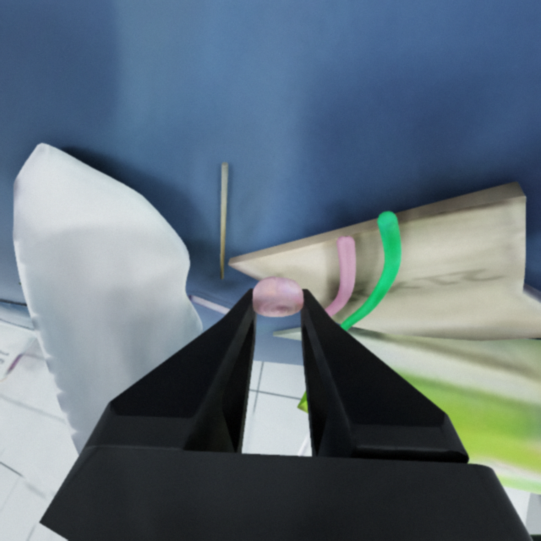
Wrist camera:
Q: Tell me the distance from the camera to the small pale pink blob at (x=281, y=292). I need it in inches. Format: JSON
A: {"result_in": 3.9}
Q: Tell me the distance from the camera to the pink curved strand at (x=343, y=242). I need it in inches. Format: JSON
A: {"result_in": 3.5}
Q: Tell me the distance from the camera to the toothpick at (x=225, y=194). I need it in inches. Format: JSON
A: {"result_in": 3.6}
Q: Tell me the distance from the camera to point (x=337, y=276). I need it in inches. Format: JSON
A: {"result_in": 4.8}
Q: Tell me the distance from the camera to point (x=415, y=489). I need it in inches. Format: JSON
A: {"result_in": 1.4}
